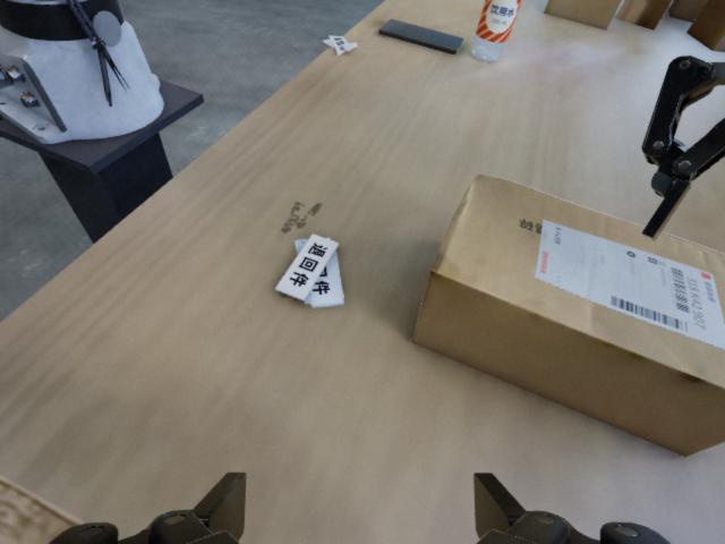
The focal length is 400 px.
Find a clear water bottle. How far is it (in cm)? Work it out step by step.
Position in the image: (494, 10)
Endpoints: (478, 23), (510, 32)
Apparent size = sqrt((510 - 478)^2 + (32 - 23)^2) = 33 px
Physical size ≈ 6.2 cm
Distance = focal length * physical size / apparent size = 400 * 6.2 / 33 = 75.2 cm
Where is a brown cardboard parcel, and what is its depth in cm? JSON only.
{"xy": [522, 304], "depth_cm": 27.6}
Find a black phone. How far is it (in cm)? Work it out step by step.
Position in the image: (434, 43)
Endpoints: (382, 26), (459, 46)
Apparent size = sqrt((459 - 382)^2 + (46 - 26)^2) = 80 px
Physical size ≈ 16.2 cm
Distance = focal length * physical size / apparent size = 400 * 16.2 / 80 = 81.0 cm
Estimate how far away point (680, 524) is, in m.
0.290
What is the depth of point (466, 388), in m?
0.339
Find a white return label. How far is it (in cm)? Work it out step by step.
Position in the image: (305, 261)
Endpoints: (295, 258), (320, 274)
Apparent size = sqrt((320 - 295)^2 + (274 - 258)^2) = 30 px
Physical size ≈ 3.0 cm
Distance = focal length * physical size / apparent size = 400 * 3.0 / 30 = 40.0 cm
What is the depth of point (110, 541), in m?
0.099
